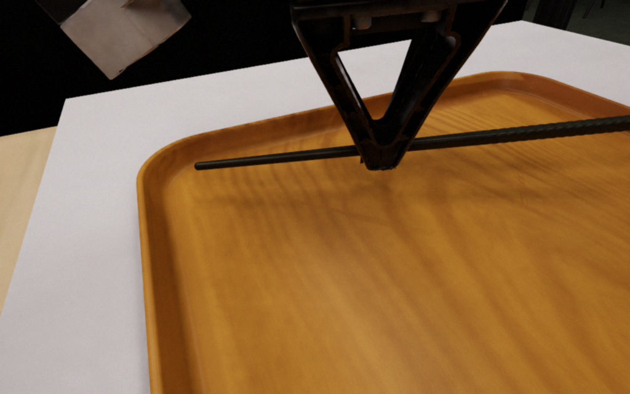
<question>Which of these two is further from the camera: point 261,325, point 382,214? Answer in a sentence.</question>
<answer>Seen from the camera, of point 261,325 and point 382,214 the further one is point 382,214.</answer>
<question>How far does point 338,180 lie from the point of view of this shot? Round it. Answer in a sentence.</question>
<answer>The depth at point 338,180 is 17 cm.</answer>
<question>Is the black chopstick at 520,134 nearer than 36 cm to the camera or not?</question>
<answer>Yes.</answer>
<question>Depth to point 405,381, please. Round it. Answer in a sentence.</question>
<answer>Relative to the camera, point 405,381 sits at a depth of 10 cm.</answer>
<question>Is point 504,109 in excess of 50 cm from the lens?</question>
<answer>No.</answer>
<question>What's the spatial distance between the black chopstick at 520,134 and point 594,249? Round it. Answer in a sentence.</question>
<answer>The 3D distance between the black chopstick at 520,134 and point 594,249 comes to 5 cm.</answer>
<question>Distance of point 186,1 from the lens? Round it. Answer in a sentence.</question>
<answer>Point 186,1 lies at roughly 89 cm from the camera.</answer>
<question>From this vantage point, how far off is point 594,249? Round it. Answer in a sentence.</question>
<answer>From the viewpoint of this photo, point 594,249 is 13 cm away.</answer>
